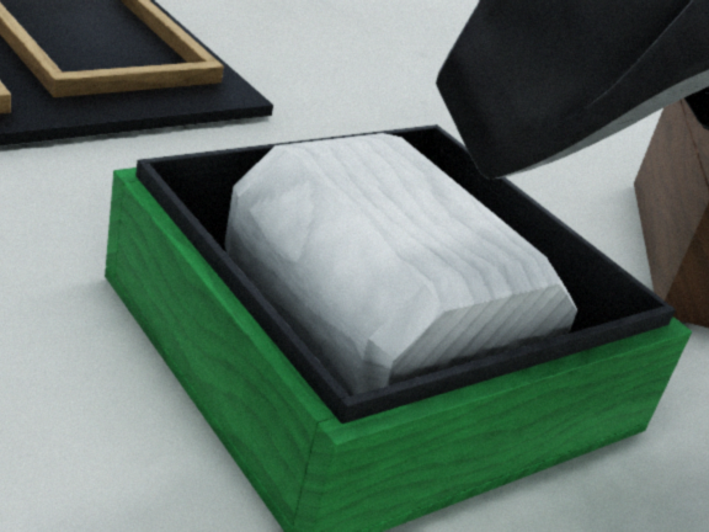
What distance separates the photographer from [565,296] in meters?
0.204

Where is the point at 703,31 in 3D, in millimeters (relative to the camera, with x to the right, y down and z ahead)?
(41, -27, 121)

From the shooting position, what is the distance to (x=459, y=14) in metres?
0.441

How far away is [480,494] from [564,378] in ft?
0.095

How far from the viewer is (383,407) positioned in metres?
0.172

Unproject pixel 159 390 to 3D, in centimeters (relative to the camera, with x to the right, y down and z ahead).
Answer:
(-3.9, 2.5, 20.9)

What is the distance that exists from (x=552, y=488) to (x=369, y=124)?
15.7 centimetres

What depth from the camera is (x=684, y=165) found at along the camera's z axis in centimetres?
27.9

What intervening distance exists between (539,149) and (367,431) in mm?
53

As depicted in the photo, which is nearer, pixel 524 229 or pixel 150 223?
pixel 150 223

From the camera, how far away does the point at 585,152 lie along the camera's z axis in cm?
34.8

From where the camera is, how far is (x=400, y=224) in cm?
20.3

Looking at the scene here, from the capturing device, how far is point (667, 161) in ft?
0.978

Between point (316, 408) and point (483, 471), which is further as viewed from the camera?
point (483, 471)

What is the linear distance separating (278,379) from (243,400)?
0.015 m

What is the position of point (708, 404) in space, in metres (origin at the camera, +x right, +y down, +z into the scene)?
(0.083, 0.032, 0.243)

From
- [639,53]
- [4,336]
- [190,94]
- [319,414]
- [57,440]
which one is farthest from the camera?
[190,94]

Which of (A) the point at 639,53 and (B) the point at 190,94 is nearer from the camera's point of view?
(A) the point at 639,53

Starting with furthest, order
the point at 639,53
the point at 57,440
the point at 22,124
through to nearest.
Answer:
the point at 22,124 → the point at 57,440 → the point at 639,53

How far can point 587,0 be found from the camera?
14.5cm

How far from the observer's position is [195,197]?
0.231m

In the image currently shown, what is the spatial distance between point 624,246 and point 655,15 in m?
0.167

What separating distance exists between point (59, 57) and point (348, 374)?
0.563ft
